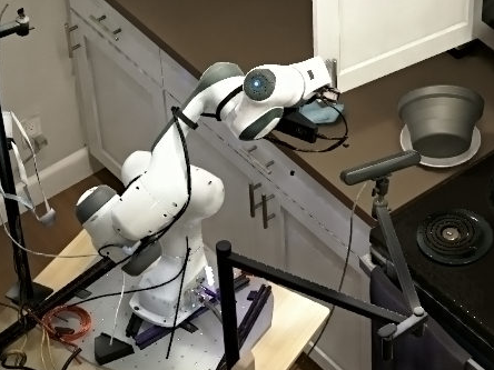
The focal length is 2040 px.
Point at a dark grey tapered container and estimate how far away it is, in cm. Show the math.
Position in the image: (426, 119)
Endpoints: (402, 121), (477, 121)
Span in pixels = 477 − 402 = 75 px
True span ≈ 18.6 cm
Distance from the camera = focal length × true span / span in pixels = 2040 × 18.6 / 75 = 505.9 cm
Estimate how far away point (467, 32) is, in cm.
472.6
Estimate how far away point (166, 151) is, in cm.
430.2
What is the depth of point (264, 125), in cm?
426.4
